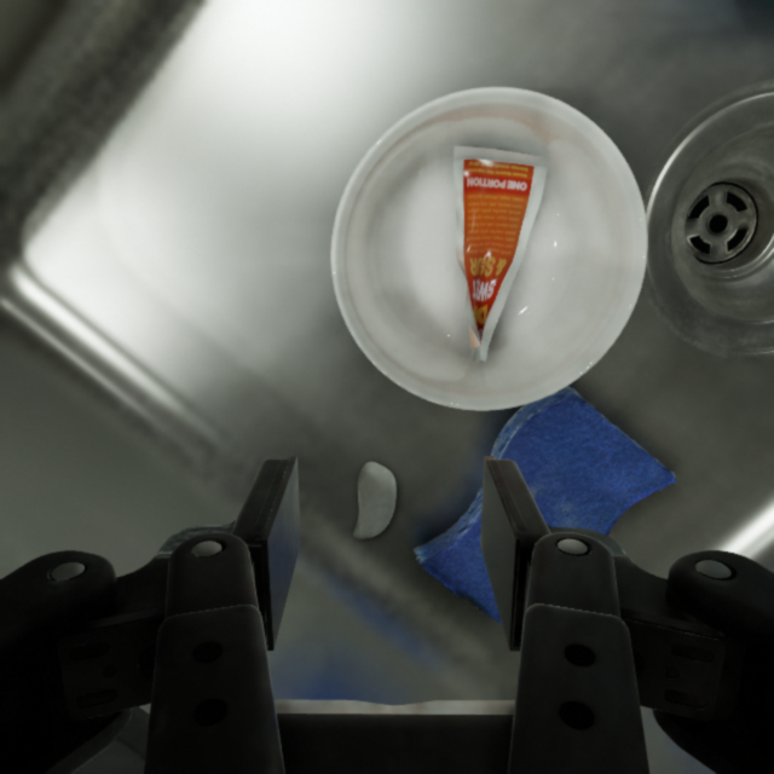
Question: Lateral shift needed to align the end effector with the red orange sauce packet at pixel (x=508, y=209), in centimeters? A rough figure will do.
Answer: 5 cm to the right

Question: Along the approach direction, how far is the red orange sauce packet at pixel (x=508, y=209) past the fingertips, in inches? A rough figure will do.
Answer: 6 in

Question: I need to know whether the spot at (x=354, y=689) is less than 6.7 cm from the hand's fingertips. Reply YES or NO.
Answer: NO

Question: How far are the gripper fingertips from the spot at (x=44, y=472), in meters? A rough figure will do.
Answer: 0.16 m

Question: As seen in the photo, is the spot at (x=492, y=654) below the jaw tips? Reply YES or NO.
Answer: YES

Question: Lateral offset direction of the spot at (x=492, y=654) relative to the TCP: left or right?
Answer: right

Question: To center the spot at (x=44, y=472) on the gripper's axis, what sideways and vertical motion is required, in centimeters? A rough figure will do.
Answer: 13 cm to the left, 3 cm down

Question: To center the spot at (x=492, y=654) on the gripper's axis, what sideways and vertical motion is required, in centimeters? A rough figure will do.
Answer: 6 cm to the right, 17 cm down

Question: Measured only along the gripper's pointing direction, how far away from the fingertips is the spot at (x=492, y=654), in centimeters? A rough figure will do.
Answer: 16 cm

